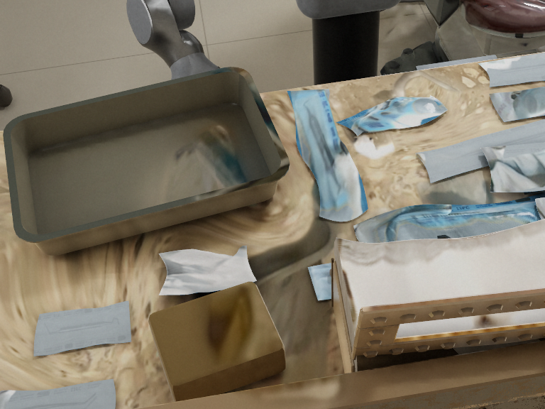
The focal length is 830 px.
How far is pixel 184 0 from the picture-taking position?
1.534m

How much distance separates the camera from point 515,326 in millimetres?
703

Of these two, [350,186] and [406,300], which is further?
[350,186]

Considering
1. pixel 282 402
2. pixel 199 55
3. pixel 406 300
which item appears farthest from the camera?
pixel 199 55

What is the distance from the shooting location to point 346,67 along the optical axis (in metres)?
1.592

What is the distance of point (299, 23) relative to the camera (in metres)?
2.846

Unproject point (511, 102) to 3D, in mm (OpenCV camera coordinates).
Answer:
(311, -133, 1077)

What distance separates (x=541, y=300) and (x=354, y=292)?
17.5 cm

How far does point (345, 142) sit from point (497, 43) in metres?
1.480

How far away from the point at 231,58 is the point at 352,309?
2098 millimetres

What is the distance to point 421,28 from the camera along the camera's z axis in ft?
9.134

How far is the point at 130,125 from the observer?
3.563ft

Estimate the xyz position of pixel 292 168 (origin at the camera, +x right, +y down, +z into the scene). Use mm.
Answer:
(24, -44, 1025)

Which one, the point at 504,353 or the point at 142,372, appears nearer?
the point at 504,353

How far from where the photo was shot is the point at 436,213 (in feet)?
3.136

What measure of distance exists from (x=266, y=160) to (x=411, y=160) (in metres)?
0.179

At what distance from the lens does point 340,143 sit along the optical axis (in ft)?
3.433
